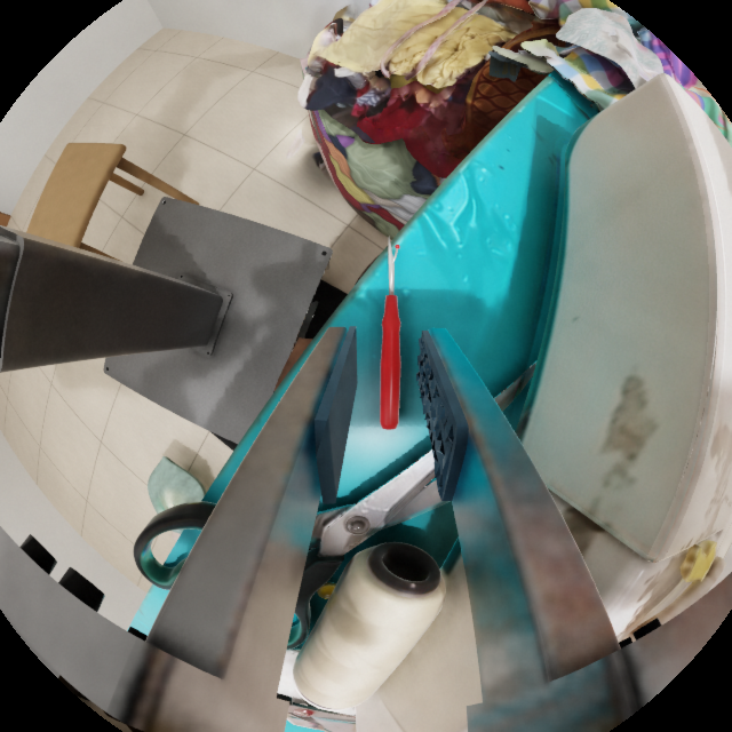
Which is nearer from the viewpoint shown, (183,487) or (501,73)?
(501,73)

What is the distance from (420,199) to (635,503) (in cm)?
71.7

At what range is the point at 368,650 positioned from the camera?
0.091m

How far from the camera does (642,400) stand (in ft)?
0.185

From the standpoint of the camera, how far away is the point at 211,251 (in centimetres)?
69.4

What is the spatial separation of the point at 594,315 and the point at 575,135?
0.104 metres

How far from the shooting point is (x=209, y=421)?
0.739m

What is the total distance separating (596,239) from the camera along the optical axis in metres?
0.084

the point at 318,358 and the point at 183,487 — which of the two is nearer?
the point at 318,358

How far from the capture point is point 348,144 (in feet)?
2.038

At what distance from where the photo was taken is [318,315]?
100.2cm

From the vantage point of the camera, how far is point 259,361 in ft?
2.412

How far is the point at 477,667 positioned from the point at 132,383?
975mm

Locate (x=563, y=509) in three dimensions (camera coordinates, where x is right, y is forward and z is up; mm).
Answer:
(62, 73, -45)

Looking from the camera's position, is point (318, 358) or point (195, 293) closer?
point (318, 358)

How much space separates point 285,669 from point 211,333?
28.61 inches

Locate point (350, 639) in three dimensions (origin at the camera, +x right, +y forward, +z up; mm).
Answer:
(-7, 95, -121)
